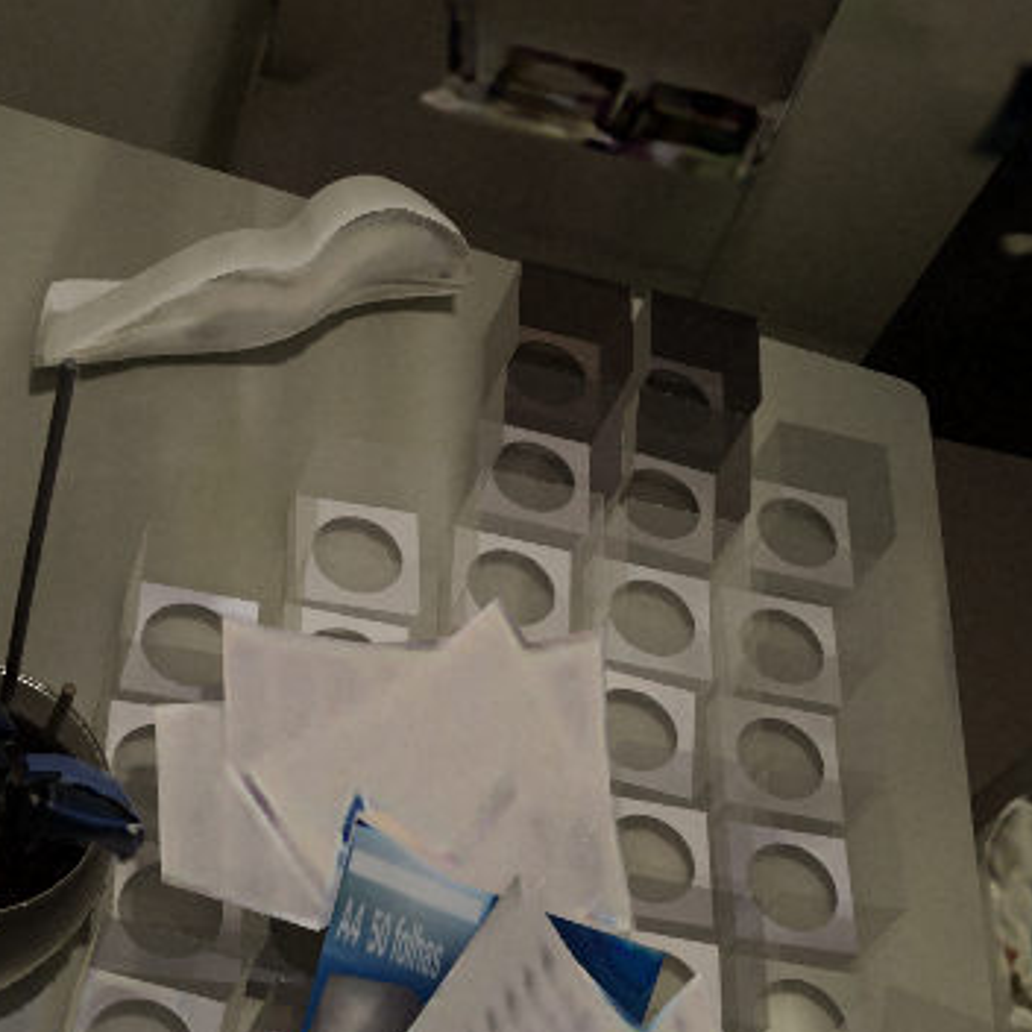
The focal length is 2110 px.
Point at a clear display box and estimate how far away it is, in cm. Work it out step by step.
Position in the image: (373, 593)
Opposite edges: (290, 586), (436, 611)
Span in pixels = sqrt((436 - 290)^2 + (611 - 586)^2) = 148 px
Real span: about 9.9 cm
Distance = focal length * real span / span in pixels = 2110 * 9.9 / 148 = 141.1 cm
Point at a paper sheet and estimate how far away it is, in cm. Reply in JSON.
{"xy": [485, 710], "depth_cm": 136.2}
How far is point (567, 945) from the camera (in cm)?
128.1
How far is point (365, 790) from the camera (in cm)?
130.4
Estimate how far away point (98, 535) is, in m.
1.479
